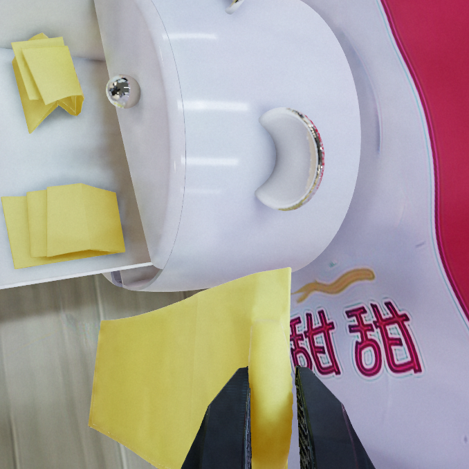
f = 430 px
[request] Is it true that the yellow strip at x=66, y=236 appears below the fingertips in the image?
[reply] No.
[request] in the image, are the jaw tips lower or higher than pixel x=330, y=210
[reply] The jaw tips are lower in the image.
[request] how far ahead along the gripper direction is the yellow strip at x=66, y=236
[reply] Around 7.5 in to go.
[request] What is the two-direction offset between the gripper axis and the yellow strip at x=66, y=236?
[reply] Shift 5.5 in to the left and 2.9 in down.
